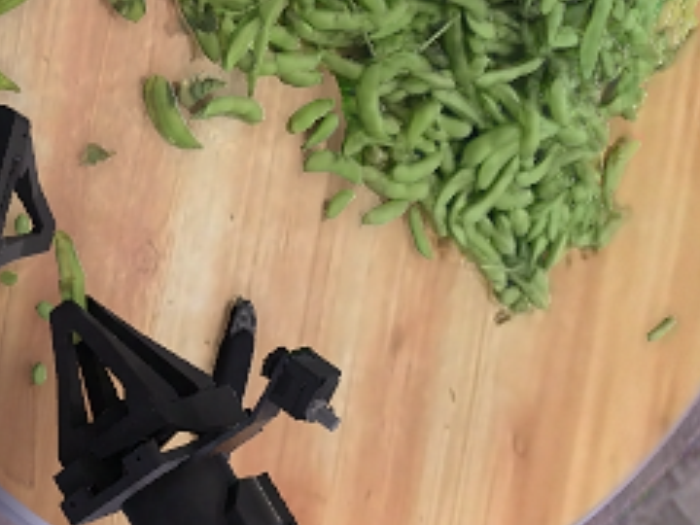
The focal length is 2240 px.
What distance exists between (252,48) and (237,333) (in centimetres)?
16.6

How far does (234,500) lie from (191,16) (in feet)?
1.027

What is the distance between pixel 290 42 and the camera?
1318 millimetres

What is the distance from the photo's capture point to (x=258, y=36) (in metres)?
1.287

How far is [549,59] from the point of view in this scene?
1.442 metres

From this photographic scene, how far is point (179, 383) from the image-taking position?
3.628 feet

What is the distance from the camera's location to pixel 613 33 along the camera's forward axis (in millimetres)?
1454

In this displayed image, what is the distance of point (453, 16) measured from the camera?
1.375 meters

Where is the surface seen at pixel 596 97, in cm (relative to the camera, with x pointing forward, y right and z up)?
(153.6, 16.9, 11.3)

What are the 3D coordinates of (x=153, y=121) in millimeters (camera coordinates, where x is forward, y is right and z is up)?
(1247, -109, 78)

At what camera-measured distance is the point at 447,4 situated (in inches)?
54.19

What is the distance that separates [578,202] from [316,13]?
304 mm

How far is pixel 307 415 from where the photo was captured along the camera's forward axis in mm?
1055

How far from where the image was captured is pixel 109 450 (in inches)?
42.58

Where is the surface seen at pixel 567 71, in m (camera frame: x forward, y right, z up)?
(1.450, 0.140, 0.123)
